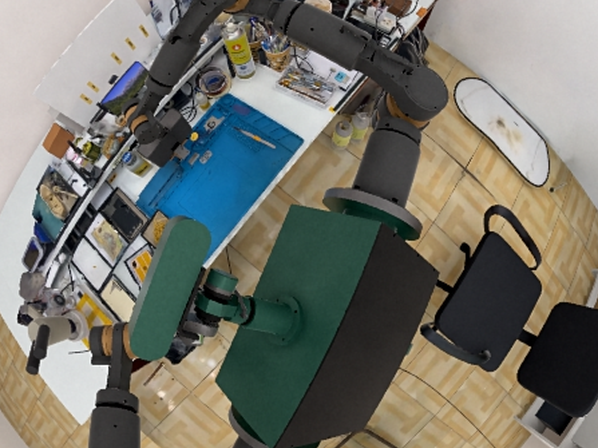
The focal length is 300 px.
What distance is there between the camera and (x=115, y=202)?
814 millimetres

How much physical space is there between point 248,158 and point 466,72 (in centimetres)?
180.6

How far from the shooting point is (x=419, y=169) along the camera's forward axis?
1.592m

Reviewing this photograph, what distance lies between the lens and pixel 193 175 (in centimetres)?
82.5

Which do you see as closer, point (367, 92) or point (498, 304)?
point (498, 304)

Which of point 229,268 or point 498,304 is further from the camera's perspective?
point 229,268

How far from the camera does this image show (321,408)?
34.1cm

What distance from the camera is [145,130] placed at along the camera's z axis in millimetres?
489

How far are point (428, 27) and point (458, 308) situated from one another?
177.5 cm

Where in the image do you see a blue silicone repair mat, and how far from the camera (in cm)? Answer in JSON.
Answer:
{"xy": [238, 175], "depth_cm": 82.4}

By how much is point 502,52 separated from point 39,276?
2563 millimetres

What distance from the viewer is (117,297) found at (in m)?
0.770

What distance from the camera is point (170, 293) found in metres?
0.261

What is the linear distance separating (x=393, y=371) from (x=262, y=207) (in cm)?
120.9

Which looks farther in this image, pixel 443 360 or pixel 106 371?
pixel 443 360

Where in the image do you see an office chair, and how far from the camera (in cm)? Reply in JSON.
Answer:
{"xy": [501, 318], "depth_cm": 107.9}

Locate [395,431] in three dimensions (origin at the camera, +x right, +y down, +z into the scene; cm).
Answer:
(61.6, 119.0, 139.9)

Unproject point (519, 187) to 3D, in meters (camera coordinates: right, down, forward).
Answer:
(1.456, -0.245, 1.583)

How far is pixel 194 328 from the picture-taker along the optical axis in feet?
0.935
